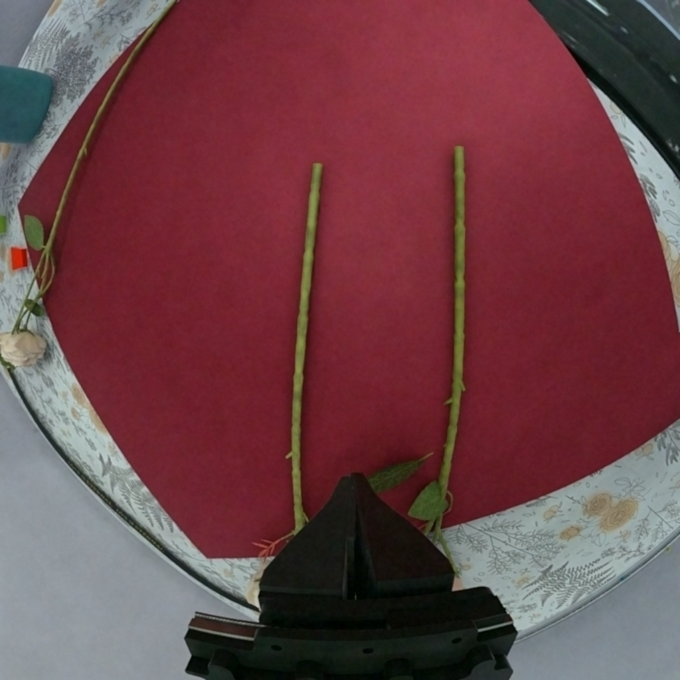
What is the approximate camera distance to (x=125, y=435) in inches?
11.82

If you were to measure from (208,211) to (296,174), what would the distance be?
0.070m

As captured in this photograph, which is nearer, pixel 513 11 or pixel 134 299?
pixel 513 11

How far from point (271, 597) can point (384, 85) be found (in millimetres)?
251

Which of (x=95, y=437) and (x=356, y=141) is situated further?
(x=95, y=437)

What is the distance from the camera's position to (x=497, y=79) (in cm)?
14.9

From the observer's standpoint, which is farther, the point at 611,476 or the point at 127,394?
the point at 127,394

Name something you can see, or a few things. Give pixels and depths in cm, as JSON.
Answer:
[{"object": "white flowers", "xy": [26, 350], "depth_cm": 25.8}, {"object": "cream peony spray", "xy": [301, 325], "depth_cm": 20.8}, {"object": "pale pink peony spray", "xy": [431, 498], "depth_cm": 22.6}]

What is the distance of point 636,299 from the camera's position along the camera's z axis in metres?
0.165

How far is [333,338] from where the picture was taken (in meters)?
0.219

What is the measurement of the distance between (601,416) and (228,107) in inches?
13.91

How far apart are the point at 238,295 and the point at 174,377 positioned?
100 mm

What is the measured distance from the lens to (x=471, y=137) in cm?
16.6

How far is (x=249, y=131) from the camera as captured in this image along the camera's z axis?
7.54 inches

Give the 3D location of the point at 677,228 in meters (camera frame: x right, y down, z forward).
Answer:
(0.246, -0.081, 0.143)

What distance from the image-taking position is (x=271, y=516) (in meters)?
0.282

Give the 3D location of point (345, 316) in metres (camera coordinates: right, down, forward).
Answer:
(0.004, -0.015, 0.214)

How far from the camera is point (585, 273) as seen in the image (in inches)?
6.73
